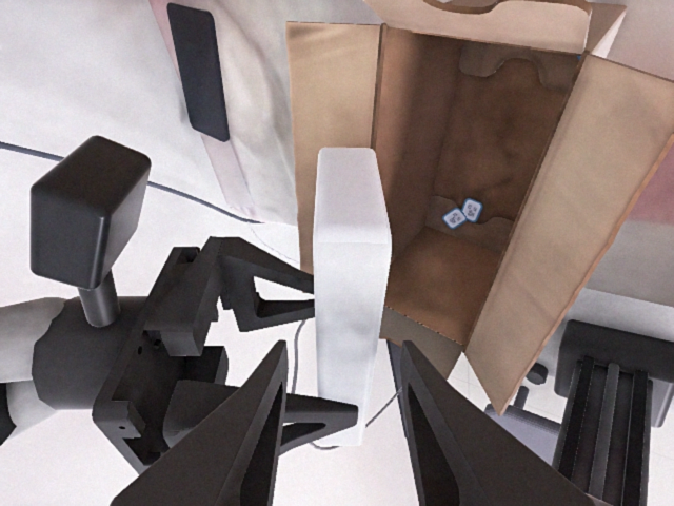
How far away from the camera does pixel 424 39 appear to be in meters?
0.24

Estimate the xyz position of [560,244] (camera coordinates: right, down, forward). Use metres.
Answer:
(0.109, -0.004, 0.180)

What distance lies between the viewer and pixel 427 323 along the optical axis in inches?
12.20

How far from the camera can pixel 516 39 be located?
0.17 meters

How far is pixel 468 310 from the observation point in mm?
320

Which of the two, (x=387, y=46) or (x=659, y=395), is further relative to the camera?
(x=659, y=395)

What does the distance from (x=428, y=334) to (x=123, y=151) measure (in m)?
0.25

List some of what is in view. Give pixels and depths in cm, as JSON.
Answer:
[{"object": "white power bank", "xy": [340, 266], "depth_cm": 11.2}, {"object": "black phone", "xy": [210, 117], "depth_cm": 53.1}]

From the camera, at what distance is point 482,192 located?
0.35 meters

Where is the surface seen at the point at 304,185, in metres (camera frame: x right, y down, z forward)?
(-0.023, -0.048, 0.263)

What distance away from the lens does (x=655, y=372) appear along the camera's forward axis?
571 millimetres

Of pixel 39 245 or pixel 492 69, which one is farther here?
pixel 492 69

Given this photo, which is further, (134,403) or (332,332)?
(134,403)

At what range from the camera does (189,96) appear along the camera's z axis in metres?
0.54

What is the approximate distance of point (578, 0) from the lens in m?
0.12

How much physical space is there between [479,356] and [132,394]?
220 mm

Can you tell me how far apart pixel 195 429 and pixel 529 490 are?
0.07 meters

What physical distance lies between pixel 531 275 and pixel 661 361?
0.57 metres
